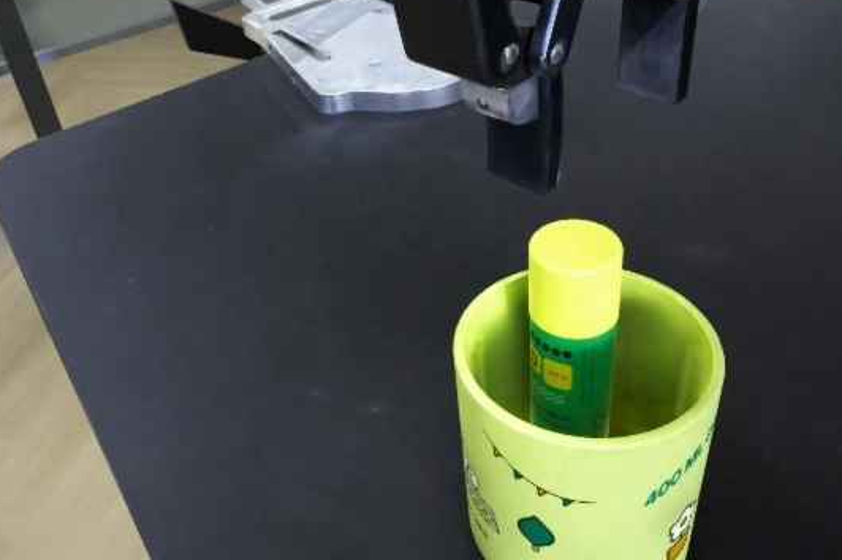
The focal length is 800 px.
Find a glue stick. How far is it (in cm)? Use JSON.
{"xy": [584, 393], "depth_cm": 28.9}
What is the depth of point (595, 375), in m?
0.28
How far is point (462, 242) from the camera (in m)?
0.48
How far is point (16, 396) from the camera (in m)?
1.50
